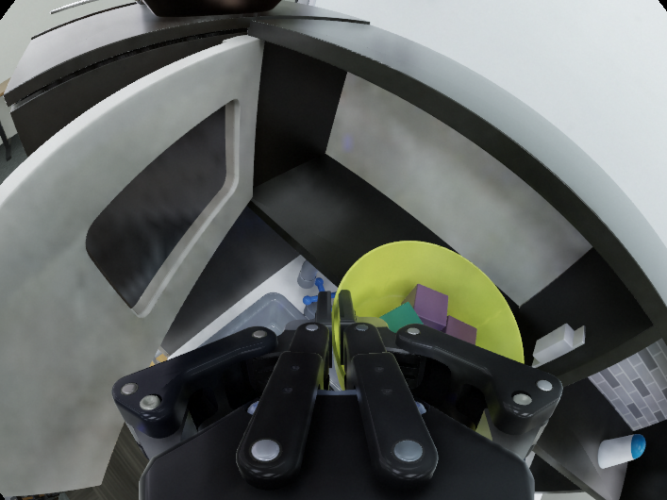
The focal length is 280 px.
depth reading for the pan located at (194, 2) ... 10.6 cm
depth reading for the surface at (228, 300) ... 38.4 cm
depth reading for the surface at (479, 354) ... 7.4 cm
